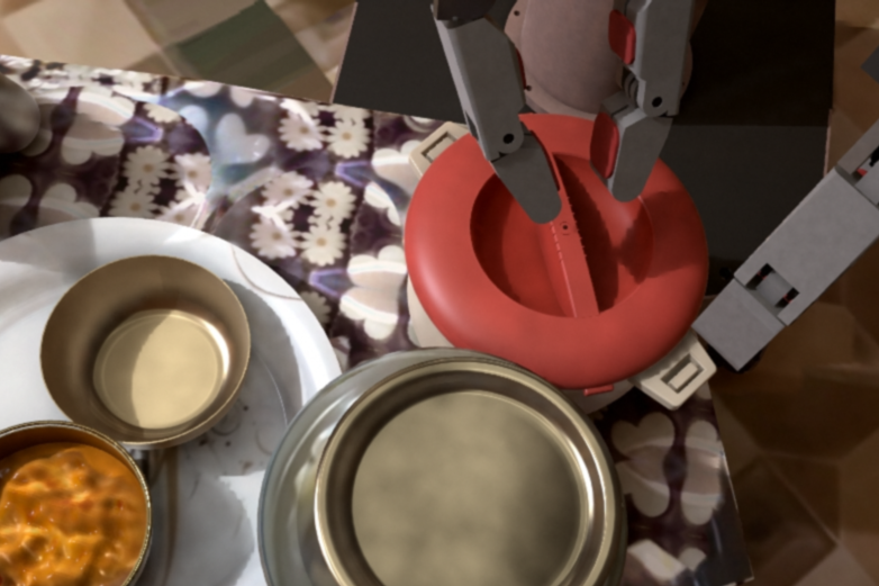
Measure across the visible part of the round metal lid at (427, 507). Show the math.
Real size ≈ 15.0 cm
Opposite edges: (313, 507), (622, 507)
Apparent size = 622 - 313 = 309 px
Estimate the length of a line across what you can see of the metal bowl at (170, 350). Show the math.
Real size ≈ 12.9 cm
Opposite edges: (56, 304), (239, 394)
Apparent size = √((239 - 56)² + (394 - 304)²) = 204 px
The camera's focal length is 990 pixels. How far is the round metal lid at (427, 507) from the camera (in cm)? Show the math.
Distance = focal length · real size / apparent size = 990 · 15.0 / 309 = 48.1 cm
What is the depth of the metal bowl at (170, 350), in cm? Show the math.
Distance = focal length · real size / apparent size = 990 · 12.9 / 204 = 62.6 cm
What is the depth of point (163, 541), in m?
0.607
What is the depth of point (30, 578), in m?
0.562
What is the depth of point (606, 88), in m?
0.920
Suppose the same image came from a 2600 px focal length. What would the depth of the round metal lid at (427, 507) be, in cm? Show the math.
Distance = focal length · real size / apparent size = 2600 · 15.0 / 309 = 126.2 cm
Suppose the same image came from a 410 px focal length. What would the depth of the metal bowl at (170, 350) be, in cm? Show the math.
Distance = focal length · real size / apparent size = 410 · 12.9 / 204 = 25.9 cm
